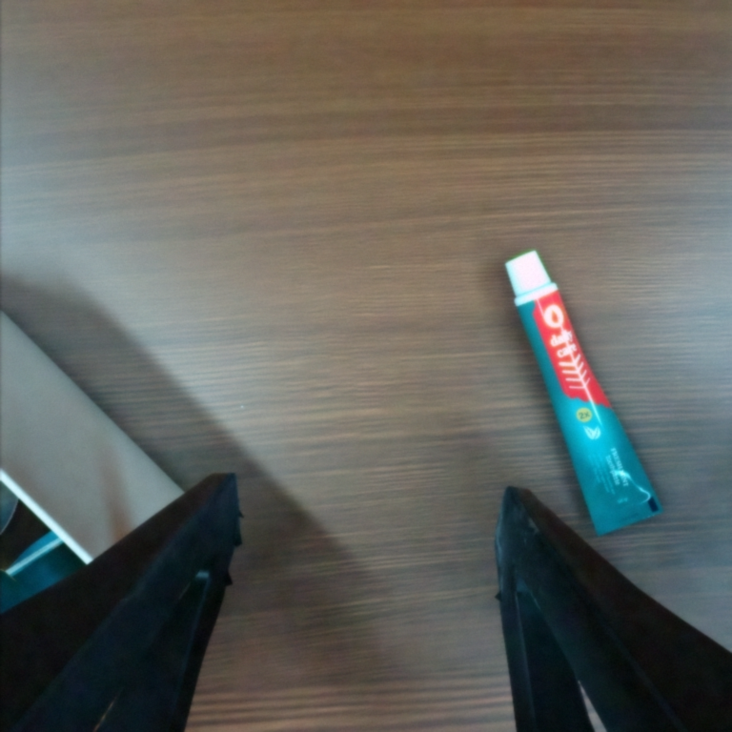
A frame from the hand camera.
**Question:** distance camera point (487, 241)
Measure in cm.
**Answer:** 27.2 centimeters

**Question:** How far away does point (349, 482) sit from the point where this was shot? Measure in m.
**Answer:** 0.263 meters

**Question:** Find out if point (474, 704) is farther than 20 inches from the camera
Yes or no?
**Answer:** no

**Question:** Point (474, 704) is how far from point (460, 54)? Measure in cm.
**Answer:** 33.0 centimeters

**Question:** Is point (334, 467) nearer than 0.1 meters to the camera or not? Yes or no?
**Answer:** no

